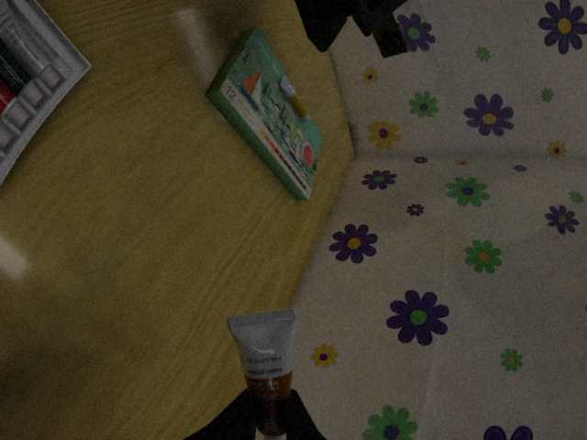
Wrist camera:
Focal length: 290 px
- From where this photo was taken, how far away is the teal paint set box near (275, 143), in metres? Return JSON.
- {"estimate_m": 0.282}
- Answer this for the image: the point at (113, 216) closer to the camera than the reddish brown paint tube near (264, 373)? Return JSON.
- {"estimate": false}
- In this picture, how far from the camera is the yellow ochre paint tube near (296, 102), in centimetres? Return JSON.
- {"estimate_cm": 30.0}
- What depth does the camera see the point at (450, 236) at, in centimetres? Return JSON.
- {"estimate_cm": 35.7}
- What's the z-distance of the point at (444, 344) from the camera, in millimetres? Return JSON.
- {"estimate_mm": 262}
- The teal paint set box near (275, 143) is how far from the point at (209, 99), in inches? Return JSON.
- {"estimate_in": 3.3}
